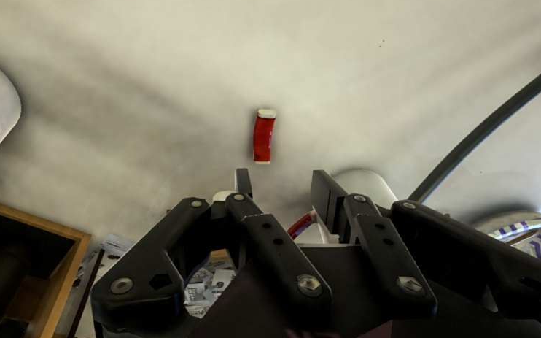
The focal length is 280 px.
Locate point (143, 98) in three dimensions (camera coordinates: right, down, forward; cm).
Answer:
(-10.2, -5.7, 20.5)

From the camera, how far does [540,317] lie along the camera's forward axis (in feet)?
0.29

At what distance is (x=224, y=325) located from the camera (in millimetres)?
68

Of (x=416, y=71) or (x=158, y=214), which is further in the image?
(x=158, y=214)

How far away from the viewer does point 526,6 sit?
21.1 centimetres

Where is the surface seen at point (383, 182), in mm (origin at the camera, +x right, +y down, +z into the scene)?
(106, 12, 290)

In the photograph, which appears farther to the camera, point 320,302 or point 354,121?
point 354,121

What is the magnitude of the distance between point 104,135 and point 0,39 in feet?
0.31

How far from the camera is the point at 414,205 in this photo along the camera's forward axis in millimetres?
131

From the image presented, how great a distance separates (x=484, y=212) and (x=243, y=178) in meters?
0.34

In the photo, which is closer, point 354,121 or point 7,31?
point 7,31

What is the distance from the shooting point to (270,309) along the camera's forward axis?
7.2 cm

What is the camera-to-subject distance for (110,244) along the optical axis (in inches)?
12.40

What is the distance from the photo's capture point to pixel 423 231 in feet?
0.44

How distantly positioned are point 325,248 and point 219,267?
18.6cm

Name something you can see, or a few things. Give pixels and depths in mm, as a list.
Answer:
- thin dark brown stick (79,306): 263 mm
- small red block (260,125): 230 mm
- power cord (501,112): 196 mm

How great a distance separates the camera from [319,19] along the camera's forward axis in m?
0.19

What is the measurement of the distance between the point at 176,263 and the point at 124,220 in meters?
0.24
